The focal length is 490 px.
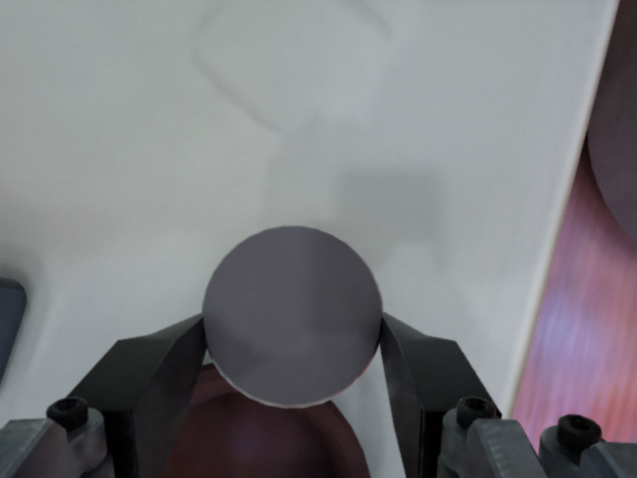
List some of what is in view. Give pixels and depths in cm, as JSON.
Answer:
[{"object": "grey lid", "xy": [291, 352], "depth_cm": 12.4}]

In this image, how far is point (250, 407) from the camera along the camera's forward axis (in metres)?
0.178

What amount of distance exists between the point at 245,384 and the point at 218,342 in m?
0.013

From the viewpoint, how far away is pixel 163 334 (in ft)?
0.350

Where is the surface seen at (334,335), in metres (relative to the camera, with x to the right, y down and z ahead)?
(0.004, 0.025, 0.125)

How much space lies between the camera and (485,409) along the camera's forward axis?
0.070 metres

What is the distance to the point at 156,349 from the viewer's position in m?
0.097

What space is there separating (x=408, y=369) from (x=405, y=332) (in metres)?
0.020

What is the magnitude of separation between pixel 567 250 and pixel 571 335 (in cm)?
11.1

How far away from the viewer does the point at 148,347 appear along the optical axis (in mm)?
98

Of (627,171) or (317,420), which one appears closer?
(317,420)

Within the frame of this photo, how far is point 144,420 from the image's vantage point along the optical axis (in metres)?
0.082

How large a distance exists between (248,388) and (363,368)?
2.9 cm

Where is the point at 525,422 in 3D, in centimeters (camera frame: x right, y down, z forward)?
(25.7, 22.8, 60.5)

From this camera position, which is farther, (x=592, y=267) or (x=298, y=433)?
(x=592, y=267)

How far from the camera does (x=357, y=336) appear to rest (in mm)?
125

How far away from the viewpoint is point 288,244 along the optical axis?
0.131m

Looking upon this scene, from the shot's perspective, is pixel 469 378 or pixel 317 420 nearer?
pixel 469 378
